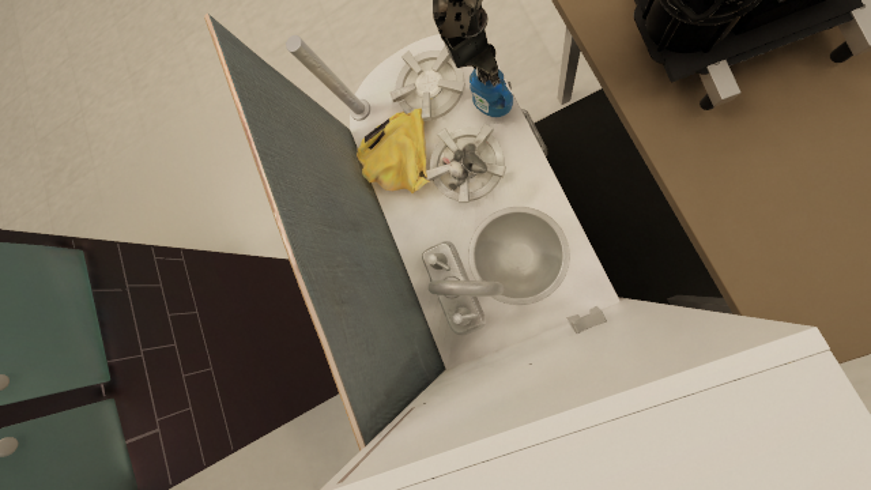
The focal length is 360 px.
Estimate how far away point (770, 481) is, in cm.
17.9
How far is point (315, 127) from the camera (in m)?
0.535
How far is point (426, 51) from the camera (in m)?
0.669
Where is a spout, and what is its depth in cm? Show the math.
Location: (475, 291)
Opposite edges: (429, 288), (503, 288)
Size in the image = 503 − 429 = 74 px
Real size ≈ 9.7 cm
Distance from the camera = focal length × real size ÷ size in the image = 360 × 9.7 ÷ 74 = 47.2 cm
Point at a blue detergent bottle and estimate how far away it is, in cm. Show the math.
Location: (487, 102)
Opposite edges: (472, 93), (511, 93)
Size in the image = 511 − 472 = 39 px
Real size ≈ 6.1 cm
Distance from the camera = focal length × real size ÷ size in the image = 360 × 6.1 ÷ 39 = 56.3 cm
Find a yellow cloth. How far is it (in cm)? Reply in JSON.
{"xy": [393, 142], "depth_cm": 60.6}
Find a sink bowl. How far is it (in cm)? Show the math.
Location: (535, 262)
Opposite edges: (484, 219), (555, 290)
Size in the image = √((555 − 484)² + (290 − 219)²) = 100 px
Real size ≈ 16.0 cm
Distance from the camera = focal length × real size ÷ size in the image = 360 × 16.0 ÷ 100 = 57.6 cm
